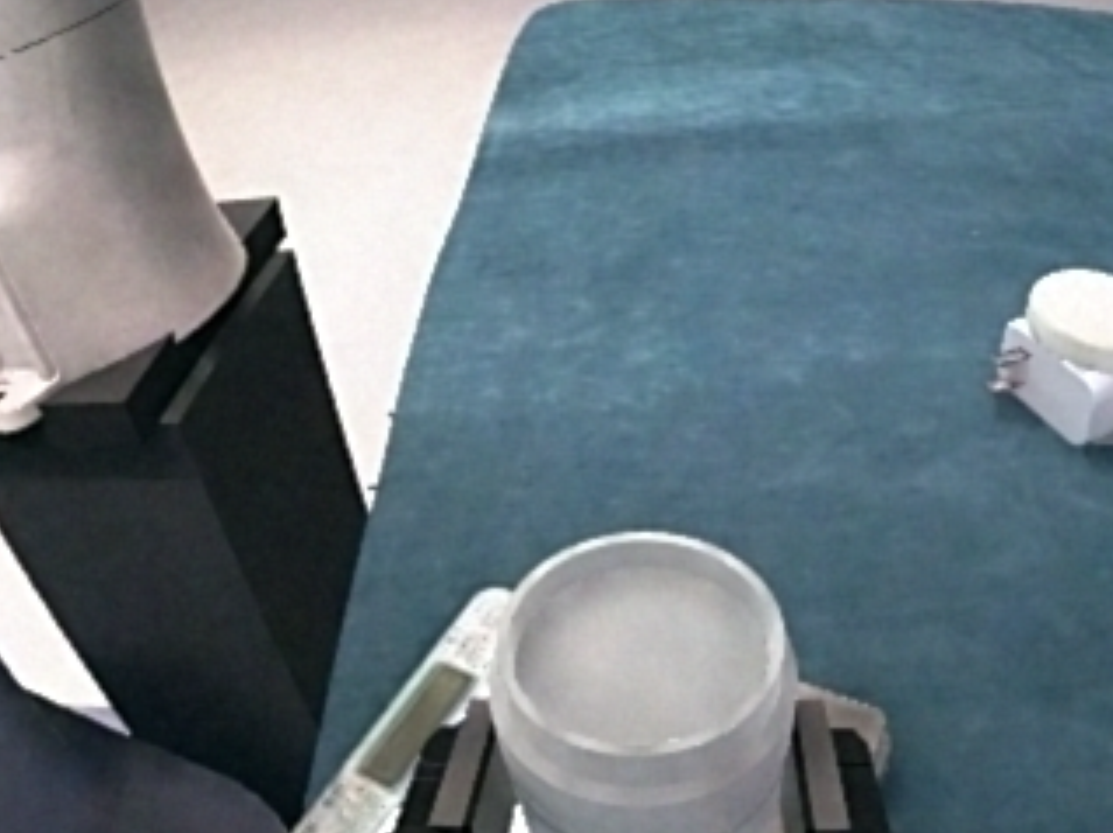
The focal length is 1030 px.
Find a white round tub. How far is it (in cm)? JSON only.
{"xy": [642, 778], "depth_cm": 14.5}
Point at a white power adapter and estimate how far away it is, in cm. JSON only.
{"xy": [1034, 376], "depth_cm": 36.5}
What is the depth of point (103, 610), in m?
0.476
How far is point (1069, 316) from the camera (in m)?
0.346
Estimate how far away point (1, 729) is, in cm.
35.4
